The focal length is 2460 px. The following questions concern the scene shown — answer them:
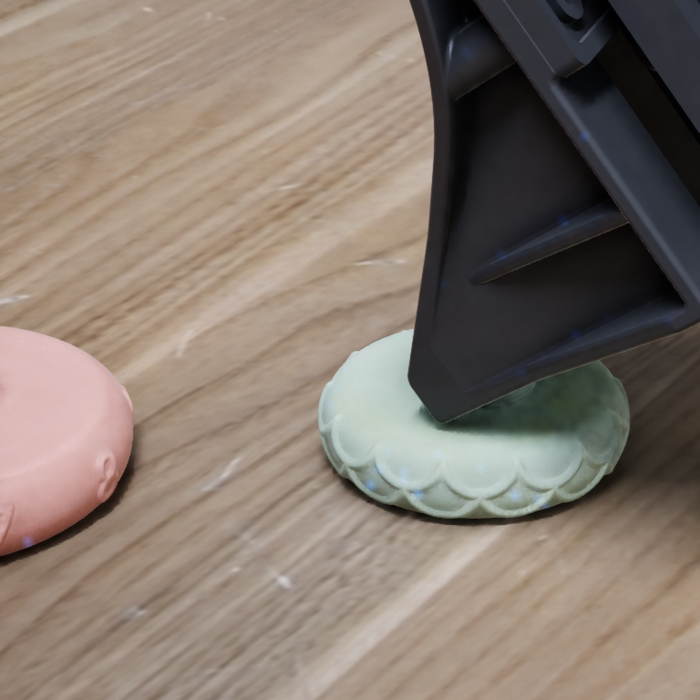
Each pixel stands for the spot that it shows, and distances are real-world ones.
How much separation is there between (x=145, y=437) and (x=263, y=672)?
95 mm

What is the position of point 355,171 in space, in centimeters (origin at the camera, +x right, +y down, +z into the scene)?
(0.2, -4.9, 67.0)

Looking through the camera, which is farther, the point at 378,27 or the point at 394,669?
the point at 378,27

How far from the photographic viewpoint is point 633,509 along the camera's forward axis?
1.683ft

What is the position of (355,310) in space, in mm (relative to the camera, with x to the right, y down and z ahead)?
(1, -10, 596)

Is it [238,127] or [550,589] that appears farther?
[238,127]

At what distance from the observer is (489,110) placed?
46.5 cm

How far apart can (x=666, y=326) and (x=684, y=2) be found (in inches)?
2.35

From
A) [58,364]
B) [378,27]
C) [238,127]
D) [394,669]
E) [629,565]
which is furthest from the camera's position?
[378,27]

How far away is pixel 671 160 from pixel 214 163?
195 millimetres

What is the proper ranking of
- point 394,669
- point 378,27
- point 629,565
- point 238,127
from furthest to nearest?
point 378,27 → point 238,127 → point 629,565 → point 394,669

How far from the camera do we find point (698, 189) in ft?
1.69

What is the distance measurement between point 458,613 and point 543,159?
0.296 ft

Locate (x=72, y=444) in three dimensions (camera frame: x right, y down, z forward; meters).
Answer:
(-0.057, 0.019, 0.507)

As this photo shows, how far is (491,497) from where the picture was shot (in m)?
0.50

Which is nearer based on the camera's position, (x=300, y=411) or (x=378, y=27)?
(x=300, y=411)

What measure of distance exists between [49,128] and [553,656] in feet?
0.96

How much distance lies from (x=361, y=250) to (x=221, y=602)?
0.535 feet

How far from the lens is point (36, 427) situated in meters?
0.51

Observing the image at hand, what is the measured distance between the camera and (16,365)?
53.6 centimetres

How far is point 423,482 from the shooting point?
1.652 feet

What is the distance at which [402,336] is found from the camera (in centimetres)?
54.7

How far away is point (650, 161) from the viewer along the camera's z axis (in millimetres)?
452
